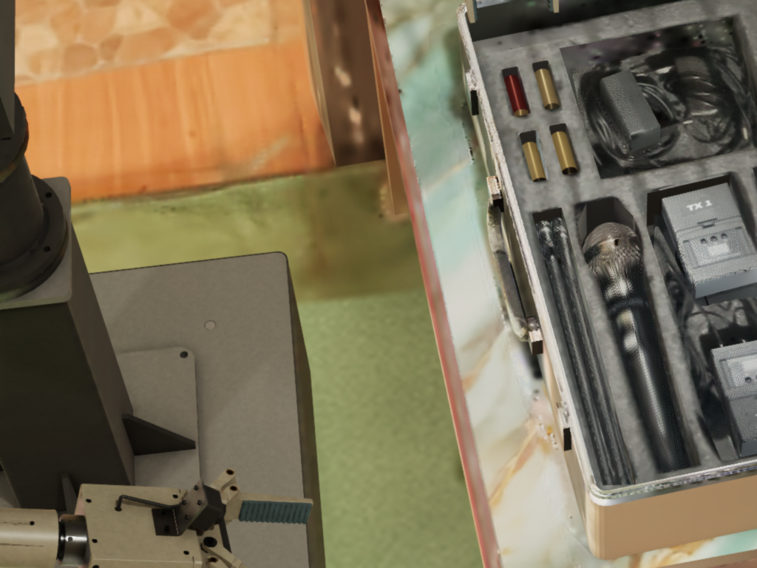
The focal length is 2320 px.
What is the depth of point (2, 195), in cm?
201.2
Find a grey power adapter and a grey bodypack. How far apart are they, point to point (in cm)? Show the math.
Grey power adapter: at (640, 128), depth ≈ 197.1 cm
Grey bodypack: at (721, 259), depth ≈ 190.3 cm
Gap across the image ≈ 12.7 cm
Depth gap = 197.1 − 190.3 = 6.8 cm
Straight-line distance = √(gap across the image² + depth gap²) = √(12.7² + 6.8²) = 14.4 cm
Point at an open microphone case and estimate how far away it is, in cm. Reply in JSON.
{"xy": [676, 498], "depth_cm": 174.6}
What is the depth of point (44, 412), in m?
2.263
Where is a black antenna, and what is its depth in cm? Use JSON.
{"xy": [545, 247], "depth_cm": 192.0}
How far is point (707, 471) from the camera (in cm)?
172.8
